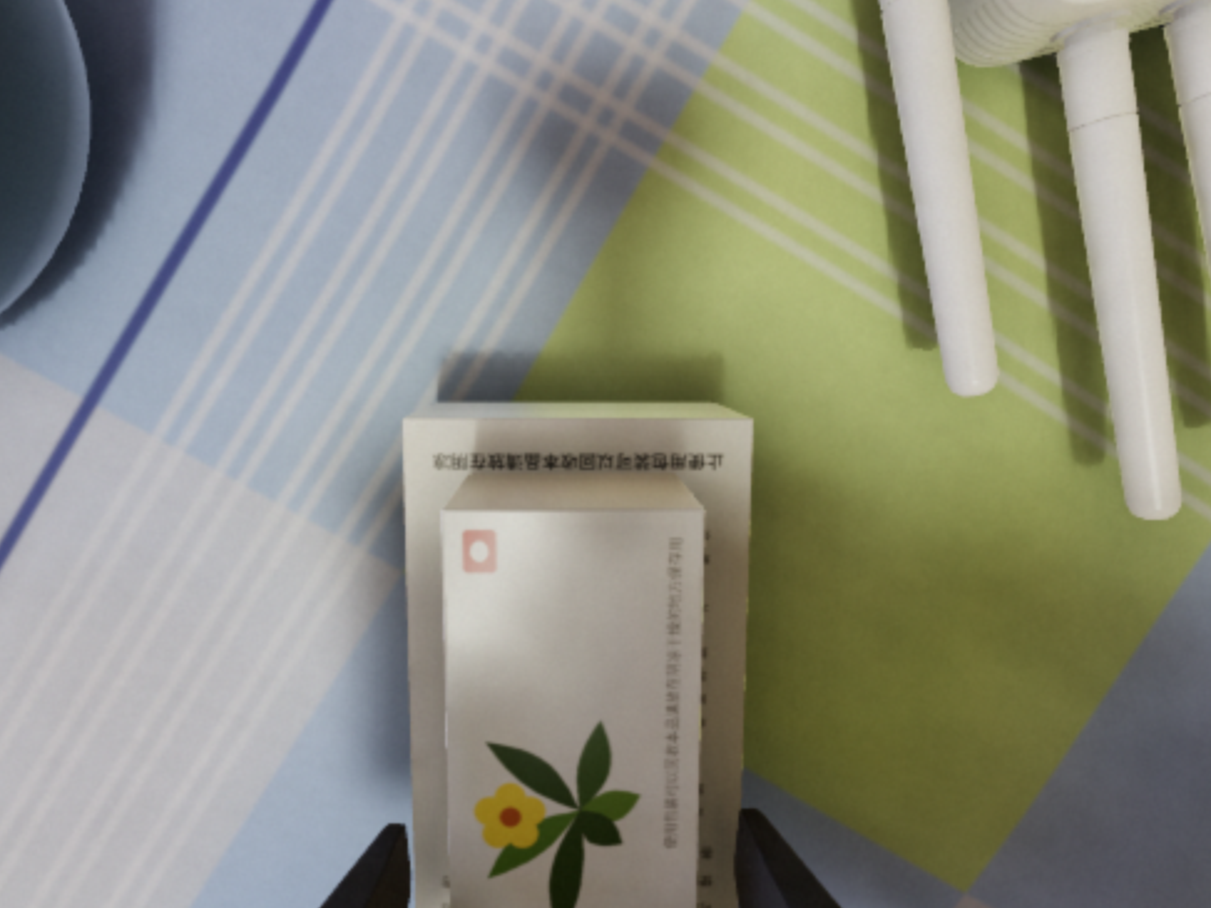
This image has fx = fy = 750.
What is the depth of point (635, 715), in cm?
10.5
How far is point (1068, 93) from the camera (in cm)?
13.5
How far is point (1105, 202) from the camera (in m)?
0.133
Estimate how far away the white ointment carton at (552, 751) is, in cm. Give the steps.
Physical size ≈ 3.5 cm
Edges: (448, 751), (698, 751)
Size in pixels = 698 - 448 = 250 px
Distance = focal length · physical size / size in pixels = 750 · 3.5 / 250 = 10.5 cm
